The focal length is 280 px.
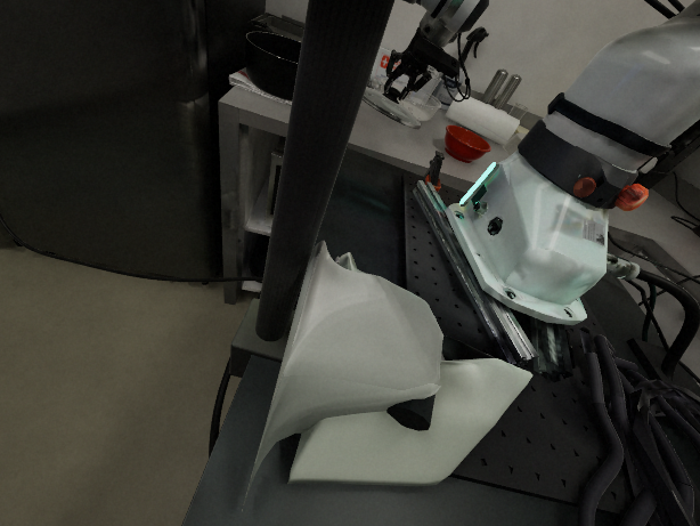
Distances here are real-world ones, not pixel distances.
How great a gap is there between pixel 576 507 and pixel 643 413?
4.91 inches

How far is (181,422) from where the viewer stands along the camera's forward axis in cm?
97.2

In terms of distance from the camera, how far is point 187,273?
1.214 m

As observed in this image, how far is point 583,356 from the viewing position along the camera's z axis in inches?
13.54

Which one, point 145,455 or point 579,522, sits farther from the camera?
point 145,455

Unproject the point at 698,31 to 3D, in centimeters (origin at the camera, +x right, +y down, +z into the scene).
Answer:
(28.8, -19.2, 23.0)

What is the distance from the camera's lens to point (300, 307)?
161 millimetres

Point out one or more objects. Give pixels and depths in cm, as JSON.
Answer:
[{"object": "white paper towel roll", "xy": [501, 126], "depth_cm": 113.2}, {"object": "white curved shell", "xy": [328, 393], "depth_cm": 15.2}]

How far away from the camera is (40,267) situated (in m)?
1.161

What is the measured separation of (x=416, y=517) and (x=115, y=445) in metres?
1.133

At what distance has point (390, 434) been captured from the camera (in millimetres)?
177

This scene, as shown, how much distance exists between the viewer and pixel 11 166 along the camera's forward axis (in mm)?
851

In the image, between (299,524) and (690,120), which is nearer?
(299,524)

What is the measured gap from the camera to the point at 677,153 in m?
1.278

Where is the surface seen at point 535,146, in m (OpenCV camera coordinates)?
(0.210, -0.132, 0.314)

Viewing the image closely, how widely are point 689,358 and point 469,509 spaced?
3.736 feet

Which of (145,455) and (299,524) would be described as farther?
(145,455)

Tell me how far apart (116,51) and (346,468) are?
95.2 centimetres
